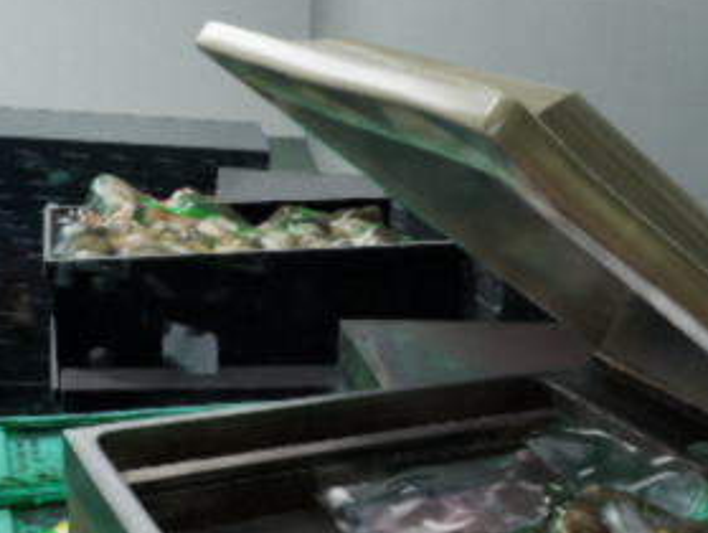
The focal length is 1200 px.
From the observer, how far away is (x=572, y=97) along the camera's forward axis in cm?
63.8

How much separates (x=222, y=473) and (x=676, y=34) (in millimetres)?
936

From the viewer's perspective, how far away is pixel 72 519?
0.977 m

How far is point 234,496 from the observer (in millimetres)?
972

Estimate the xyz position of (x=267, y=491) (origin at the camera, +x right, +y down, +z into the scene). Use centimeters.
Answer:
(-7.0, 18.3, 98.4)

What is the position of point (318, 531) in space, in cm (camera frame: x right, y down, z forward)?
(-2.8, 21.4, 97.4)

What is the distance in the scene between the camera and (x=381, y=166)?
97.4cm

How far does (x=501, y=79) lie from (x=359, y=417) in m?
0.455

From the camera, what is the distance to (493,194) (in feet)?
3.250

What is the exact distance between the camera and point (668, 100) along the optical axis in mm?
1591

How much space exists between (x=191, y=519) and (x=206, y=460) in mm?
48

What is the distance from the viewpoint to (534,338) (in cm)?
165.5

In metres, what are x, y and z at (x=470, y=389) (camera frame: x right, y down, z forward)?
(0.110, 0.116, 1.124)

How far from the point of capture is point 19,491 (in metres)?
1.216

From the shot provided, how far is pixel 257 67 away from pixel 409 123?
199 mm

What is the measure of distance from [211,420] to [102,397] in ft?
2.377

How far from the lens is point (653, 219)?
0.651 metres
